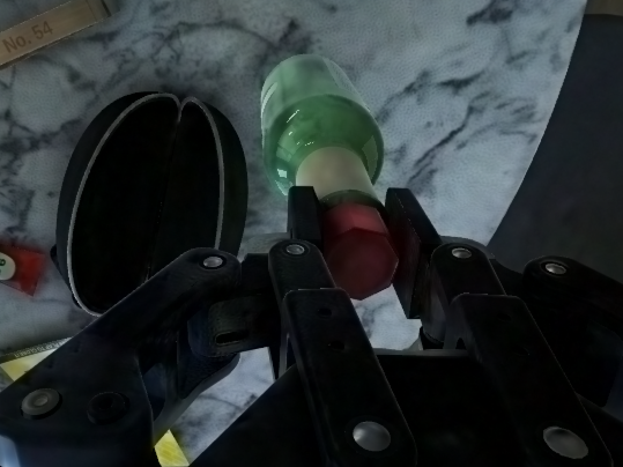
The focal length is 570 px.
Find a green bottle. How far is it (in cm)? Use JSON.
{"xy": [333, 127], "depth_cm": 21.0}
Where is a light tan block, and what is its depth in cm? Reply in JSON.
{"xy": [8, 47], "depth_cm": 30.6}
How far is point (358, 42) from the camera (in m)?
0.353
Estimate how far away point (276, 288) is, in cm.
11.5
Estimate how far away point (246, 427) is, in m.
0.084
